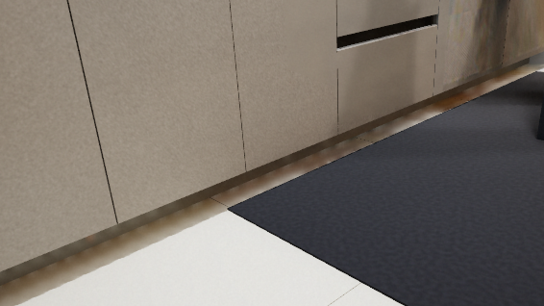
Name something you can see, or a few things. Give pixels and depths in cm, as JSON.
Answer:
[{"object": "drawer", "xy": [370, 66], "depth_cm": 141.5}, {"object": "cupboard door", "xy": [459, 52], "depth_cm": 174.6}]

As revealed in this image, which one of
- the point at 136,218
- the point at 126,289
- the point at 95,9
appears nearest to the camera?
the point at 95,9

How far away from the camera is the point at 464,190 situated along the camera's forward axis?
1.196 m

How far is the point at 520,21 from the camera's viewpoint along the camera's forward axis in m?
2.020

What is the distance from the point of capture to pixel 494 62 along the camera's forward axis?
1949mm

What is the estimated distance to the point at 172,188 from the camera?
103.4cm

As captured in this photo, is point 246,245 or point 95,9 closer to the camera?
point 95,9

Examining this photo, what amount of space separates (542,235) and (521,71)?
5.149 feet

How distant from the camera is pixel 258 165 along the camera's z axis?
3.922ft

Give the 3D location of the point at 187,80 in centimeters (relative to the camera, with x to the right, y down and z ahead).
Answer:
(-17.9, -15.4, 100.1)

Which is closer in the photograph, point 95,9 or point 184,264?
point 95,9

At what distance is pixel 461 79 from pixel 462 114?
5.69 inches

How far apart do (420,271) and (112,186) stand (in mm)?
620

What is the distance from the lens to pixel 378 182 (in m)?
1.270

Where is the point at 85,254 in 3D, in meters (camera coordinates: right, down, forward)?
(-0.420, 0.227, 1.030)

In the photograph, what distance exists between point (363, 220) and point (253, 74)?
0.425 metres

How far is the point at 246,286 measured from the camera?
88.9 cm

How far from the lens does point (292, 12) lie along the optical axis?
1160 millimetres
